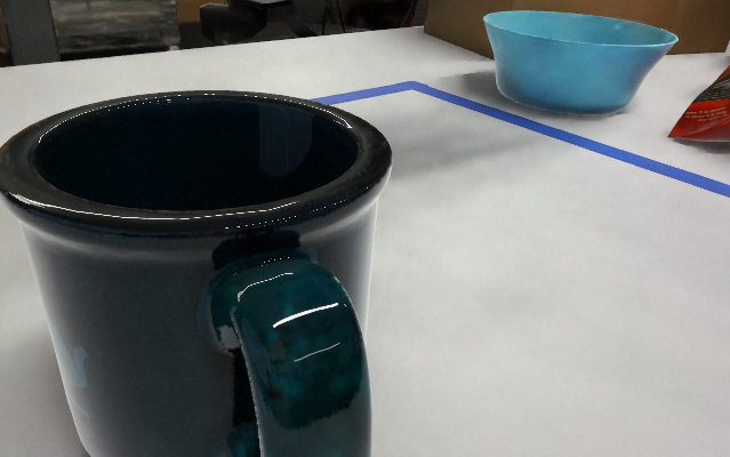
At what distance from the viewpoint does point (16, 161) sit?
140 mm

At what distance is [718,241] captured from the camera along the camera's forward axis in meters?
0.32

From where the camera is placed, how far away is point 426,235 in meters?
0.31

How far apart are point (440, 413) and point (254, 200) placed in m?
0.10

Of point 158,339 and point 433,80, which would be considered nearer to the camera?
point 158,339

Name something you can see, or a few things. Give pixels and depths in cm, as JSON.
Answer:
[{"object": "blue bowl", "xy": [552, 54], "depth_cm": 48.9}, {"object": "dark teal mug", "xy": [205, 315], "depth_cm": 13.0}]

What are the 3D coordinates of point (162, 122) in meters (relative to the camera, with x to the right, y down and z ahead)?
(-0.068, -0.035, 0.194)

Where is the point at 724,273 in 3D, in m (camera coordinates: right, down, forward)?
(0.183, 0.023, 0.293)

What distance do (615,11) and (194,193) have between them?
2.283ft

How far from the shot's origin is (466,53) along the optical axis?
0.74m

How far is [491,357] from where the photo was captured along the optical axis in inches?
8.94

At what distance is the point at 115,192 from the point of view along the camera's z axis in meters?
0.19

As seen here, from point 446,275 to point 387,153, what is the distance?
0.13 metres

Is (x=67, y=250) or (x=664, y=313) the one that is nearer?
(x=67, y=250)

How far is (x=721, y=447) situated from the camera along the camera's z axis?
19.3 centimetres

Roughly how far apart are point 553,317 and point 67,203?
20.0 cm

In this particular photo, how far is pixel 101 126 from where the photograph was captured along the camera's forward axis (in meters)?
0.18

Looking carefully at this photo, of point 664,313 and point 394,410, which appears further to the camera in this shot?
point 664,313
